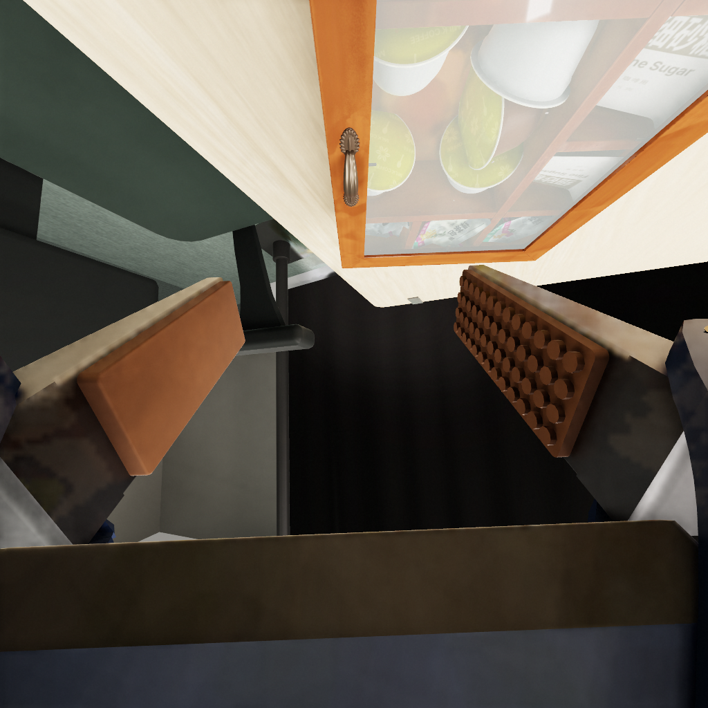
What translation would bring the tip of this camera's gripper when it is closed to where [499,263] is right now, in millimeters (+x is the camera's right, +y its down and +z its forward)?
(220, -117, 345)

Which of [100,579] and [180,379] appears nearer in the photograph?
[100,579]

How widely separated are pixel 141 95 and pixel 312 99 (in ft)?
0.338

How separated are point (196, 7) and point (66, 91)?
1.053ft

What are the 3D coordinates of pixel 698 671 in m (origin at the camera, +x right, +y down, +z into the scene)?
(0.015, 0.013, 0.013)

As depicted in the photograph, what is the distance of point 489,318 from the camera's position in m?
0.069

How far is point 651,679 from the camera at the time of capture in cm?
1.3

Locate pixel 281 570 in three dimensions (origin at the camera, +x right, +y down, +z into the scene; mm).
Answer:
(-4, 13, 18)

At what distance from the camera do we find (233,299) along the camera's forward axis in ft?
0.290

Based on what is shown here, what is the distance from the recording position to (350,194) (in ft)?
0.566

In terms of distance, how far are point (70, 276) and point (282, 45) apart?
1.762 feet

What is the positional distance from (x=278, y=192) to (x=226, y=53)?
112 mm

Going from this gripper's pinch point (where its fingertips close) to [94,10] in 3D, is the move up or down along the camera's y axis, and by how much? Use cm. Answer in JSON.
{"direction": "up", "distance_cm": 14.4}

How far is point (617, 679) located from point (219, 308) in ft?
0.279

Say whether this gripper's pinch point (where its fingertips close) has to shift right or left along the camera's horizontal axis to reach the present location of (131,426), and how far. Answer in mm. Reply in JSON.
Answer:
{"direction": "left", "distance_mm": 32}

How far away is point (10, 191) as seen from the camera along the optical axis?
456mm

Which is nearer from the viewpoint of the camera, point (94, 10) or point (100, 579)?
point (100, 579)

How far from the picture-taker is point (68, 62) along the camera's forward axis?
294 mm

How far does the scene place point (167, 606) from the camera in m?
0.016

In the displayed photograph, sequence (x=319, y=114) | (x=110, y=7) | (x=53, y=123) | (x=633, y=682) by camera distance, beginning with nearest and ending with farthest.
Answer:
1. (x=633, y=682)
2. (x=110, y=7)
3. (x=319, y=114)
4. (x=53, y=123)

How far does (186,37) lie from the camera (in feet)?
0.500

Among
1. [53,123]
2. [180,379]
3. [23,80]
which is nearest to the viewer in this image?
[180,379]

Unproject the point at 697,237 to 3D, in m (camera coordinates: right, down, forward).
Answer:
(0.446, -0.151, 0.386)

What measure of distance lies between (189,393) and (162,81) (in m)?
0.214

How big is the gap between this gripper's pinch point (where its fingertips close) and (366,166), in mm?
108

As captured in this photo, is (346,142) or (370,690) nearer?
(370,690)

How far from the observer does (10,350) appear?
414 mm
